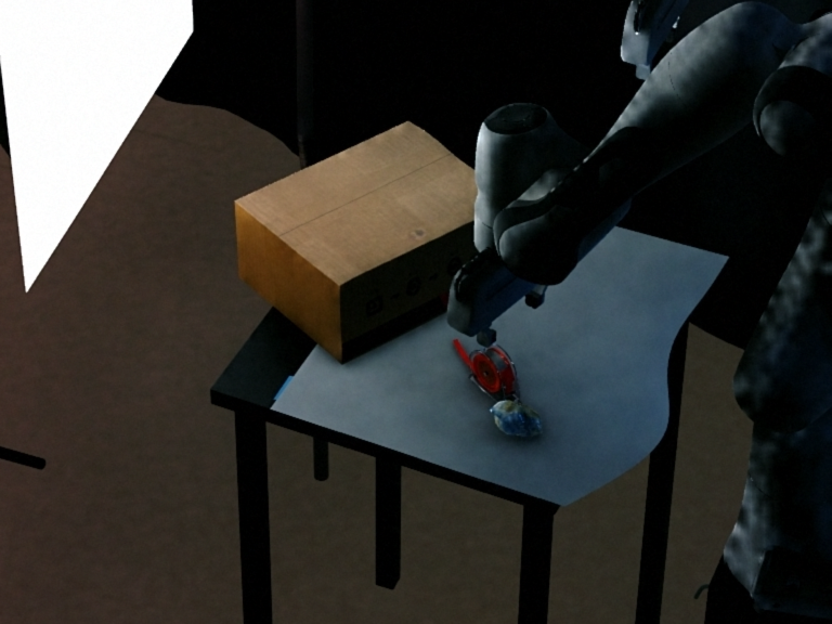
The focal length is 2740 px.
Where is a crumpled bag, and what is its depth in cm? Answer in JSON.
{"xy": [530, 418], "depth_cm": 327.6}
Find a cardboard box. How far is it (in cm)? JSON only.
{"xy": [381, 229], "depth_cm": 340.5}
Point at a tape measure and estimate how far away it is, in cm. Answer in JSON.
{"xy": [485, 376], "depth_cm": 334.9}
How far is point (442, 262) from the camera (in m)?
3.424
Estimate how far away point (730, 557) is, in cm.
312.0
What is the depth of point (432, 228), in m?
3.408
